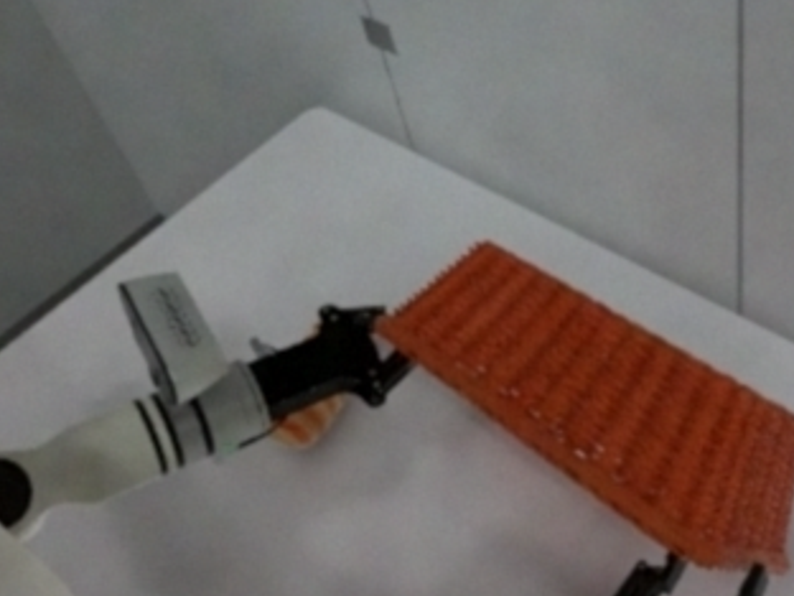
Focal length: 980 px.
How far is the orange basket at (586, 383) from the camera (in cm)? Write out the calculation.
Actual size: about 28.1 cm
Opposite edges: (410, 298), (791, 515)
Size in the image = sqrt((791 - 410)^2 + (515 - 298)^2) = 438 px
Distance = focal length * actual size / size in the image = 980 * 28.1 / 438 = 62.9 cm
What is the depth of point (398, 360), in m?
0.727
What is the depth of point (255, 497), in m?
0.840
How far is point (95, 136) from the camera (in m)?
2.187
